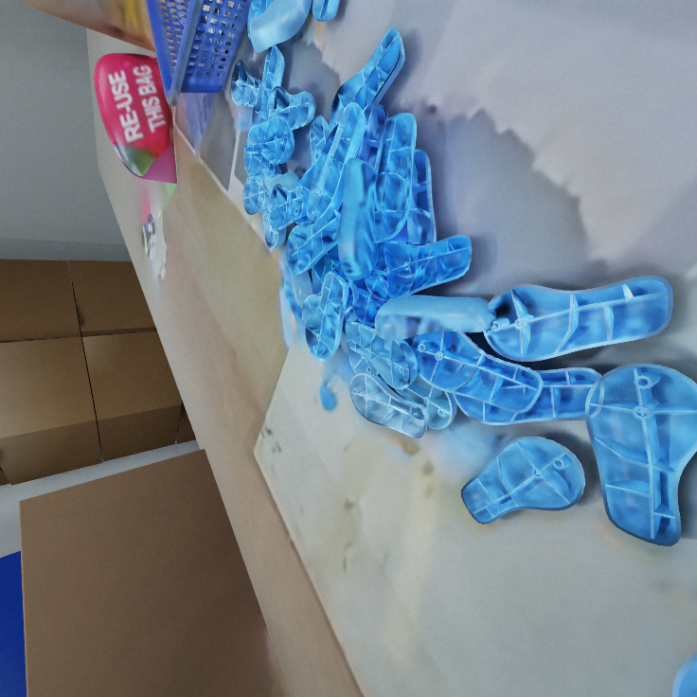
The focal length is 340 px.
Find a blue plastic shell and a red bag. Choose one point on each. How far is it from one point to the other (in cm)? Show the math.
Blue plastic shell: at (646, 469), depth ≈ 14.6 cm
Red bag: at (151, 122), depth ≈ 58.7 cm
Difference across the image ≈ 63.7 cm
Depth difference = 58.7 − 14.6 = 44.1 cm
Straight-line distance = √(difference across the image² + depth difference²) = √(63.7² + 44.1²) = 77.5 cm
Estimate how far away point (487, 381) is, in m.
0.189
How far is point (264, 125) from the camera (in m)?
0.326
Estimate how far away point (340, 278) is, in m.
0.239
